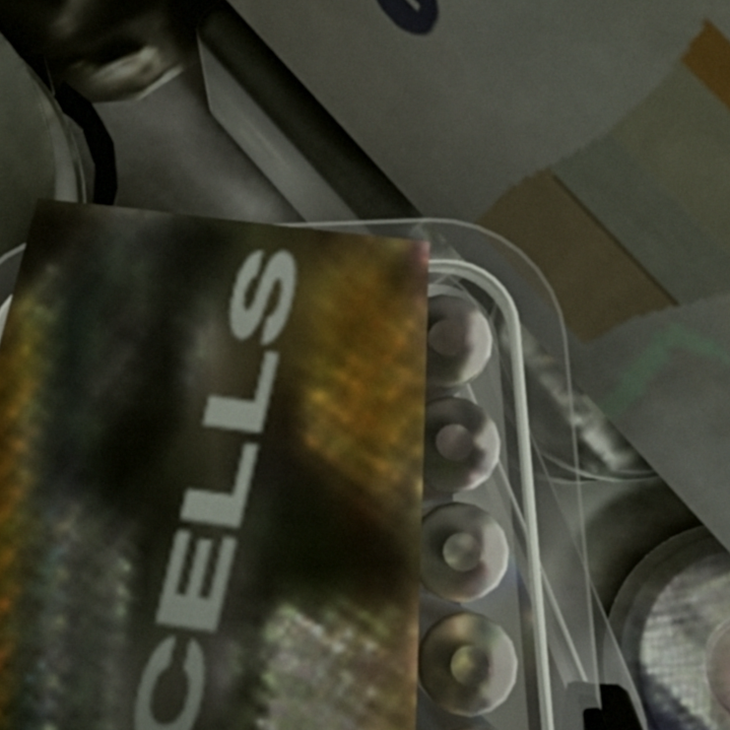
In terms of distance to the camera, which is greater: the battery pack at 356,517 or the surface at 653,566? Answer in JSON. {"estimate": "surface at 653,566"}
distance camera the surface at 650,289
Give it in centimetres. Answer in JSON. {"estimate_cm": 13.7}
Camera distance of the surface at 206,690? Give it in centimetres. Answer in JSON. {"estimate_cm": 11.3}
